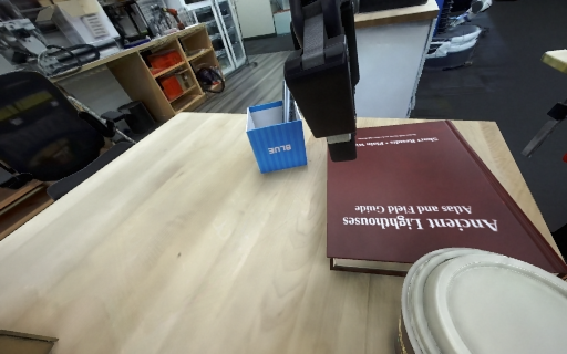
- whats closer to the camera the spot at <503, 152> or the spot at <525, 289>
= spot at <525, 289>
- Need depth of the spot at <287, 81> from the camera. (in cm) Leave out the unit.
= 8.9
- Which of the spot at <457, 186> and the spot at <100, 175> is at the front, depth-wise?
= spot at <457, 186>
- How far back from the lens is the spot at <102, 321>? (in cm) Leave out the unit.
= 24.3
